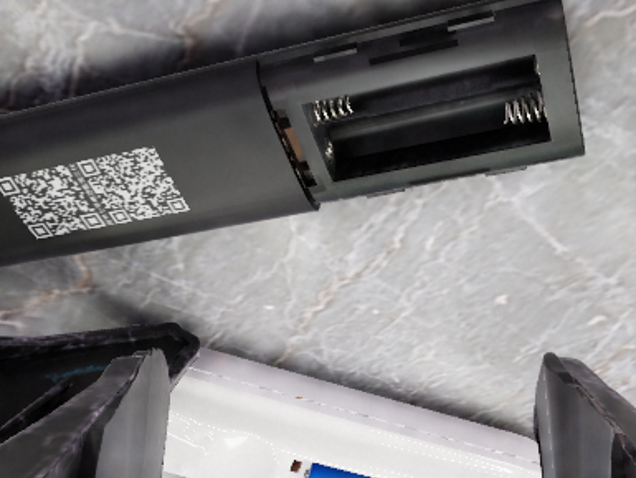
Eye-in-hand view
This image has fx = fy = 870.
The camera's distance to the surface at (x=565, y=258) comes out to 8.5 inches.
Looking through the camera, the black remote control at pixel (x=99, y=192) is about 7.8 inches away.
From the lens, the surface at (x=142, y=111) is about 7.2 inches away.
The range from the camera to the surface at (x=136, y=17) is 7.3 inches.
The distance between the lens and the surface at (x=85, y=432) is 4.0 inches.
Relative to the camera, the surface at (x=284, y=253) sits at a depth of 8.9 inches.
